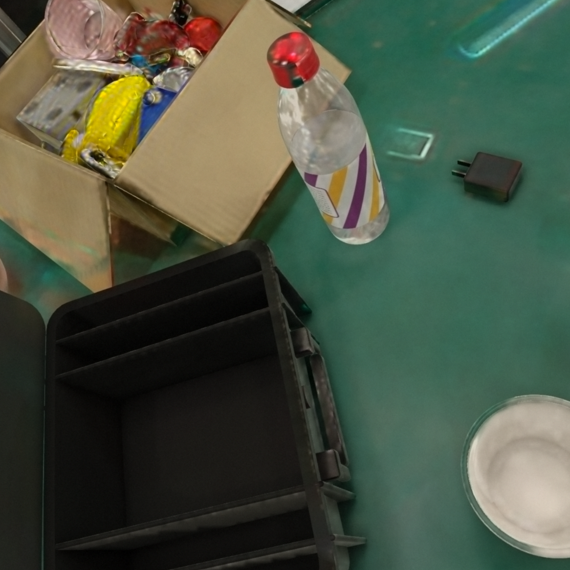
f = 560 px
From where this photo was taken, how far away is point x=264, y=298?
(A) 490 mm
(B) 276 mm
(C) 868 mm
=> (A) 490 mm
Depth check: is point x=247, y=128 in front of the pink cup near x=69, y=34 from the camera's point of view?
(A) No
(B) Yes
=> (B) Yes
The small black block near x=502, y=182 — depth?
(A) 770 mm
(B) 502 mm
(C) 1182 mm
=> (B) 502 mm
